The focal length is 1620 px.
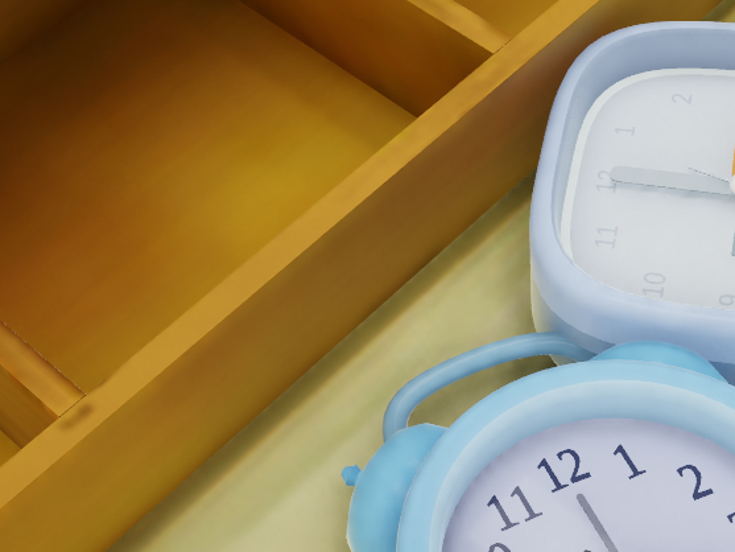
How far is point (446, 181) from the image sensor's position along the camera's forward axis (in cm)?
36.9

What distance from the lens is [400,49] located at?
39.4 cm

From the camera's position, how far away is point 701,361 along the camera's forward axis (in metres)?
0.331

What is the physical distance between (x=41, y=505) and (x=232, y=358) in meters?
0.052

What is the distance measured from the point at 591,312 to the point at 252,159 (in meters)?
0.104

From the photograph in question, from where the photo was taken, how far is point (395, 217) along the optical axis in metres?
0.359

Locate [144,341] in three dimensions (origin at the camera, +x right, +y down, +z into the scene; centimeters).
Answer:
(-5.1, 1.5, 36.9)

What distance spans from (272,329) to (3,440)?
0.215 feet

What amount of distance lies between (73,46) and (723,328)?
0.191m

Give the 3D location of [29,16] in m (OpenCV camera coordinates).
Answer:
(-0.088, -0.068, 0.420)

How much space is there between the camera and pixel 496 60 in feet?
1.203

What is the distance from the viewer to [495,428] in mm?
314

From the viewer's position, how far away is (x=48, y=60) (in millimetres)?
423

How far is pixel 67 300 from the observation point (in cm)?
37.6

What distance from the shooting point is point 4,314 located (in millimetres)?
374

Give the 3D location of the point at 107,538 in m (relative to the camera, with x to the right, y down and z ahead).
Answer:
(-0.055, 0.055, 0.340)
